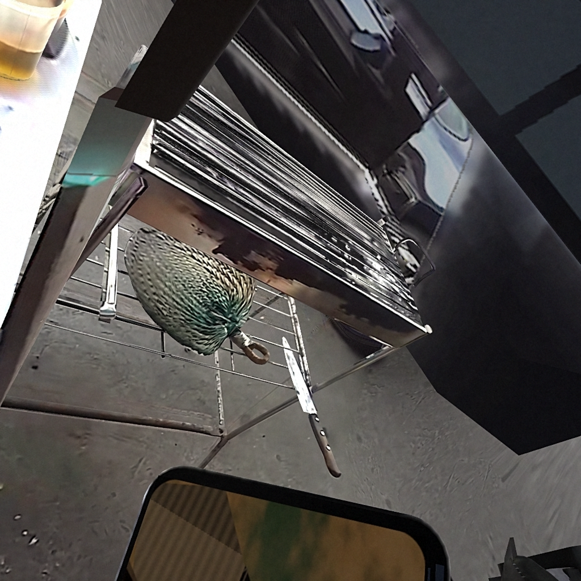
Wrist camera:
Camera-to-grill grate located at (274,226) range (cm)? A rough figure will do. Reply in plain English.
Close to 53 centimeters.
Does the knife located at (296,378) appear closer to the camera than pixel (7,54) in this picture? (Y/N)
N
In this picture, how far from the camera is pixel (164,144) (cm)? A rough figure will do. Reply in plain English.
52 centimeters or so.
